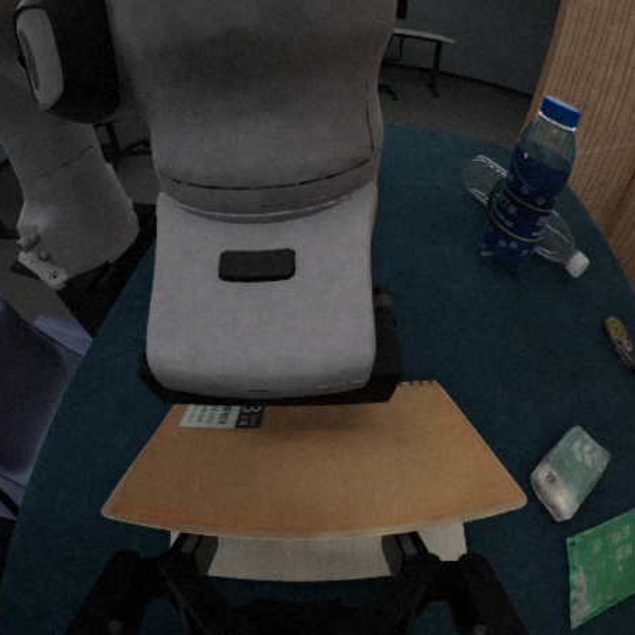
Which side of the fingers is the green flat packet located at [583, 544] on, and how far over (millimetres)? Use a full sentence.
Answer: Measured sideways from the fingers, the position of the green flat packet located at [583, 544] is 236mm right.
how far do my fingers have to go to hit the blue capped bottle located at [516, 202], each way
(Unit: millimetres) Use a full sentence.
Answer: To touch the blue capped bottle located at [516, 202], the robot must shift its gripper 225mm right, 234mm up and 125mm forward.
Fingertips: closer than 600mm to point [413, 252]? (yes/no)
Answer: yes
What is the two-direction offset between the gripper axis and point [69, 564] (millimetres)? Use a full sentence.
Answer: For the TCP to aim directly at point [69, 564], the required in-plane correction is 187mm left and 92mm down.
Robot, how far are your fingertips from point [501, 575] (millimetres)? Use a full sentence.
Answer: Point [501, 575] is located 175mm from the end effector's fingertips.
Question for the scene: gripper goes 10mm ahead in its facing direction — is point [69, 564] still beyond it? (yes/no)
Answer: yes
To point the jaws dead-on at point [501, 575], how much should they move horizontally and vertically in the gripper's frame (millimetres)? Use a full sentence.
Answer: Aligning the claw with point [501, 575] in the end effector's frame takes 151mm right and 87mm down.
